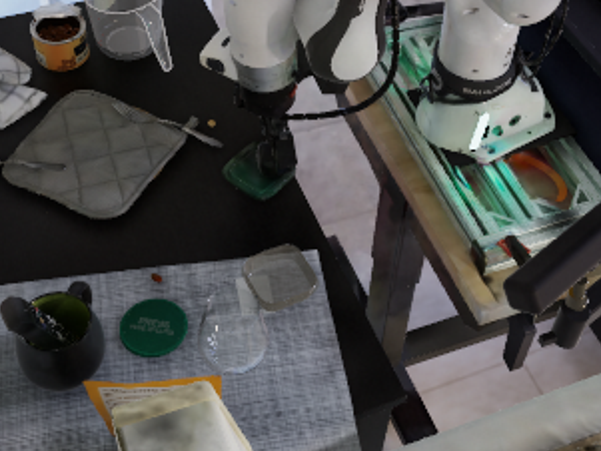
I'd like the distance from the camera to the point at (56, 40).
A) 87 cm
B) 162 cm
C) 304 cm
B) 162 cm
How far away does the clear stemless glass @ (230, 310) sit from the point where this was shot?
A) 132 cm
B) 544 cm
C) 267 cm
A) 132 cm
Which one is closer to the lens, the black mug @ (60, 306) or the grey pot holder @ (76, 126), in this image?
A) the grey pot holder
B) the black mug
B) the black mug
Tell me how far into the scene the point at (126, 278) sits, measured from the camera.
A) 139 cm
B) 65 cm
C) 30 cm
A) 139 cm
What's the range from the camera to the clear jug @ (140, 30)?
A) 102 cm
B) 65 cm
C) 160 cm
C) 160 cm
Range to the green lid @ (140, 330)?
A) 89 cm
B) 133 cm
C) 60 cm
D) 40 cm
B) 133 cm
